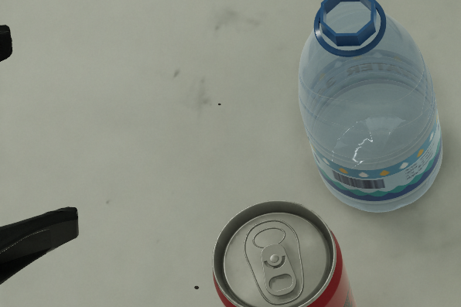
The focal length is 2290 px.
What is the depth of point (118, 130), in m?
1.183
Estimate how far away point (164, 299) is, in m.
1.141
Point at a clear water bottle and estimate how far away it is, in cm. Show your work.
Position in the image: (354, 90)
Endpoints: (300, 112), (433, 85)
Size in the image = sqrt((433 - 300)^2 + (112 - 85)^2) = 136 px
Real size: about 6.4 cm
Depth = focal length * real size / size in the image = 2290 * 6.4 / 136 = 107.8 cm
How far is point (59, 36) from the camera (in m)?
1.209
